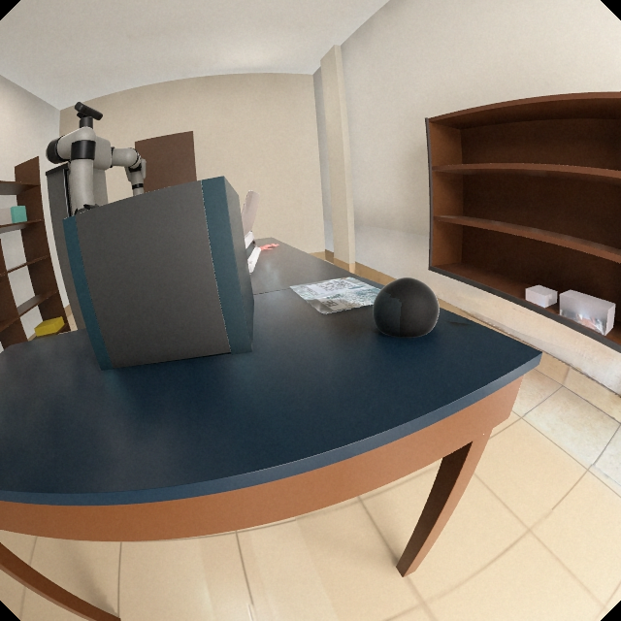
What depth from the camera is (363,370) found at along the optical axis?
0.308 meters

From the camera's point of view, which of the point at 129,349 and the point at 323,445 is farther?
the point at 129,349

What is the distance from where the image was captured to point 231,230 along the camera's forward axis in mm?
328

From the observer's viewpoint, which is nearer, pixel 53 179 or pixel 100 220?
pixel 100 220

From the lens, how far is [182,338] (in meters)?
0.353

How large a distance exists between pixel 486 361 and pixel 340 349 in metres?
0.179

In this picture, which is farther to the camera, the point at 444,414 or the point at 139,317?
the point at 139,317

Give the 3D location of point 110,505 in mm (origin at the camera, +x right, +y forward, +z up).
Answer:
(-161, 159, -156)

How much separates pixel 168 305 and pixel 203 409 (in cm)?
14.8

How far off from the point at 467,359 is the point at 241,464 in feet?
0.853

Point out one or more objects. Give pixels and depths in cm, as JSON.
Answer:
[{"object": "clear sleeve", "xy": [333, 293], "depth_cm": 58.1}]

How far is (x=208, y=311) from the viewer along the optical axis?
0.349 meters

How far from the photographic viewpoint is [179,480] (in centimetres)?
17.6

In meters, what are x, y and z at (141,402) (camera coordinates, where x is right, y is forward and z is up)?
(-0.186, 0.273, -0.101)

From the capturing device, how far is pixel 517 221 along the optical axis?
134.4 cm

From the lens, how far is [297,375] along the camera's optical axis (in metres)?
0.313

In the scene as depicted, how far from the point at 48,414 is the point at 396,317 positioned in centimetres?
45.7

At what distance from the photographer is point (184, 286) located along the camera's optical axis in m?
0.335
